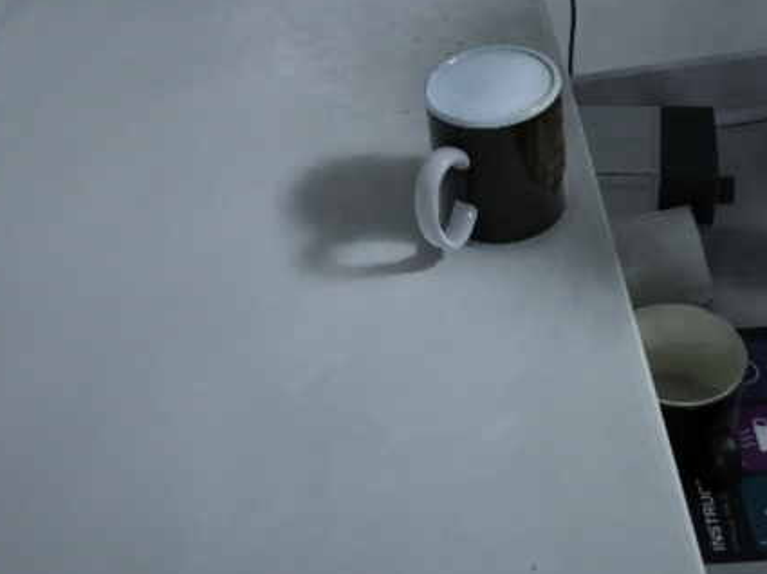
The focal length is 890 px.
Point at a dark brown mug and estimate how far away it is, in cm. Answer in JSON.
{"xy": [518, 154], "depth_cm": 54.0}
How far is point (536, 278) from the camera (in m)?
0.562
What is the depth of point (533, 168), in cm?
55.0
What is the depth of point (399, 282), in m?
0.584
